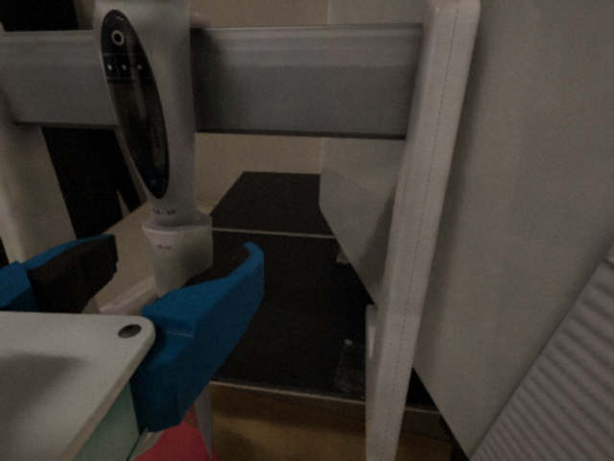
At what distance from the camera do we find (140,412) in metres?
0.09

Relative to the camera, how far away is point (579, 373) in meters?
0.10

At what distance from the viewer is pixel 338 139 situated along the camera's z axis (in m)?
0.33

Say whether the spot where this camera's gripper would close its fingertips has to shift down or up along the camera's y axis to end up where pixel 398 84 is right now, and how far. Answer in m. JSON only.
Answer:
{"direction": "up", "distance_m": 0.091}

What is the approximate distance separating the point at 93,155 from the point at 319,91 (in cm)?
87.2

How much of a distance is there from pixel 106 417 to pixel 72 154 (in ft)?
2.93

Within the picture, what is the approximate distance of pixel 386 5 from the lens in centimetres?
20.2

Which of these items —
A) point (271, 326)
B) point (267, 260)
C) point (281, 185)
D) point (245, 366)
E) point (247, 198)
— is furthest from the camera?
point (281, 185)

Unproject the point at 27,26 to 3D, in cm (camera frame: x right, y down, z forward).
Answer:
(-58.9, -42.9, 61.3)

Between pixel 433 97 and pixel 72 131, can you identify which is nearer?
pixel 433 97

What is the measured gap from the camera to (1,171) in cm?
18.9

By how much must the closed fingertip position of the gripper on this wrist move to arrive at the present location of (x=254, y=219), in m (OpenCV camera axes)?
(-0.013, -0.039, 0.333)

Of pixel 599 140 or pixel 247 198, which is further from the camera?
pixel 247 198

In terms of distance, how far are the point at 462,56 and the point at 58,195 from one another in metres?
0.28

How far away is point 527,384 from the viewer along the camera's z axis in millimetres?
122

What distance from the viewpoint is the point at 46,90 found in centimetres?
17.8

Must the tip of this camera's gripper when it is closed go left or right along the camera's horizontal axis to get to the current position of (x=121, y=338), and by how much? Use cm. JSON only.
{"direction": "right", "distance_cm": 2.3}

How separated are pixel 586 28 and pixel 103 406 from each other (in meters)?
0.18

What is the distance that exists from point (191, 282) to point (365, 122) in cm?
11.7

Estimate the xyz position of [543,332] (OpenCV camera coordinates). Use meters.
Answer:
(0.098, 0.042, 0.120)

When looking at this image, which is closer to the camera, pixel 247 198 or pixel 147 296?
pixel 147 296

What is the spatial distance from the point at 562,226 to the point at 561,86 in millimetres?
49

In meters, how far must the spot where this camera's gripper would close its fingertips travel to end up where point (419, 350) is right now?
0.18

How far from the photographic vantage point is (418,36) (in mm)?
135

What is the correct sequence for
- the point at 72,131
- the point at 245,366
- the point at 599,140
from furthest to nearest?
1. the point at 72,131
2. the point at 245,366
3. the point at 599,140

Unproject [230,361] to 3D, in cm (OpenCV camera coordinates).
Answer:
(-7.5, 12.9, 28.8)

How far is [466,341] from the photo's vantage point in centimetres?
16.6
